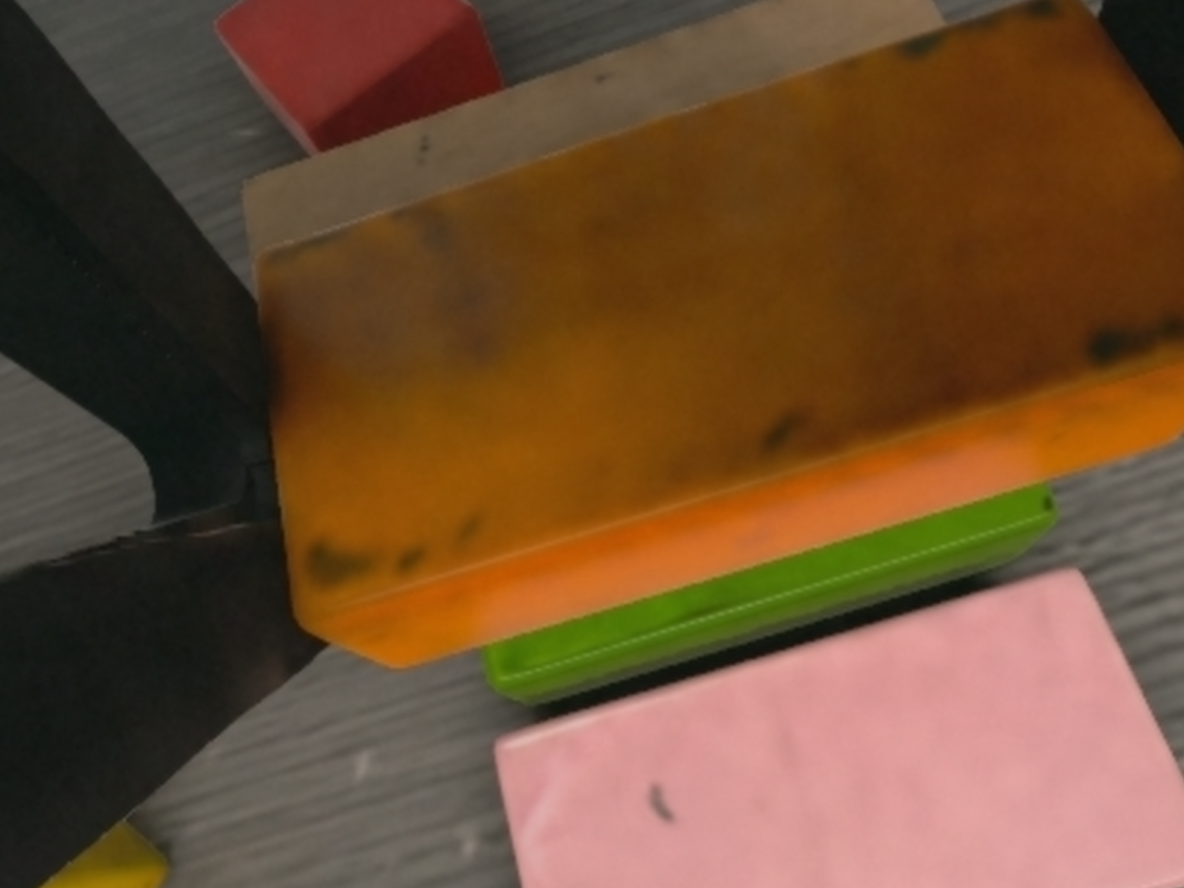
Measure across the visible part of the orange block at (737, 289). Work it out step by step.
Physical span ≈ 3.0 cm
Edges: (679, 111), (820, 544)
Apparent span = √((820 - 679)² + (544 - 111)²) = 455 px
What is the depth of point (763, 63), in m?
0.08
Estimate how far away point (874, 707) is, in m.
0.07
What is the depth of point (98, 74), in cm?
13.8
